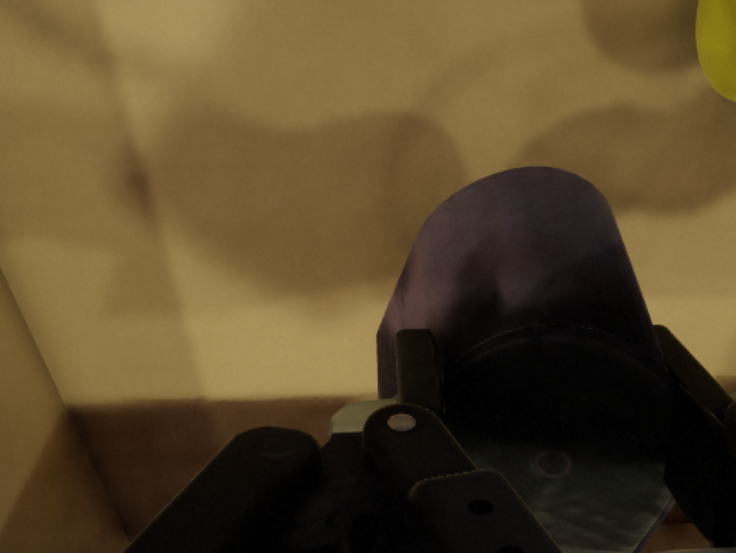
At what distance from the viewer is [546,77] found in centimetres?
20.0

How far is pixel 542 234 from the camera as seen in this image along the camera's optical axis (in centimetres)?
15.9

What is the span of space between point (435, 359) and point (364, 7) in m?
0.086

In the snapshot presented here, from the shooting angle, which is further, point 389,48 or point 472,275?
point 389,48

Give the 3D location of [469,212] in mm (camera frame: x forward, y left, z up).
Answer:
(172, -21, 14)

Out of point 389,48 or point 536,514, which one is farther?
point 389,48

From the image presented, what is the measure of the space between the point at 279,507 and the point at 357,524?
15mm

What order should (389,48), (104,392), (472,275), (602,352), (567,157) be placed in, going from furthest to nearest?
(104,392), (567,157), (389,48), (472,275), (602,352)

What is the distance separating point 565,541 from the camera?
160 mm

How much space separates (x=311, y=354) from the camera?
266mm

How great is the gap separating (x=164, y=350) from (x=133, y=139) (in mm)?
79

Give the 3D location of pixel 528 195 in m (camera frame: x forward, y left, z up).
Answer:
(0.168, -0.033, 0.017)

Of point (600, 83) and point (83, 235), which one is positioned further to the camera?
point (83, 235)

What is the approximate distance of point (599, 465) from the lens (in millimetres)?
150

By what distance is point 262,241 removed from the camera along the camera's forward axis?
234mm

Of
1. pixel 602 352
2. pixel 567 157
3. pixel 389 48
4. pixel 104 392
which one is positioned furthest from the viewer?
pixel 104 392

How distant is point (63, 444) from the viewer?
0.278 m

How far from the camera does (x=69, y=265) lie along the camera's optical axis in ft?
0.783

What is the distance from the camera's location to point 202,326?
0.841ft

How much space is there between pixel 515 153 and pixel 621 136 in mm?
28

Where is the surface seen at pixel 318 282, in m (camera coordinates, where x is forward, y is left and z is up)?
(0.244, 0.015, -0.002)

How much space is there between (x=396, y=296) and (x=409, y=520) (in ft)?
0.318

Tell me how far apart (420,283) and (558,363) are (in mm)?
43
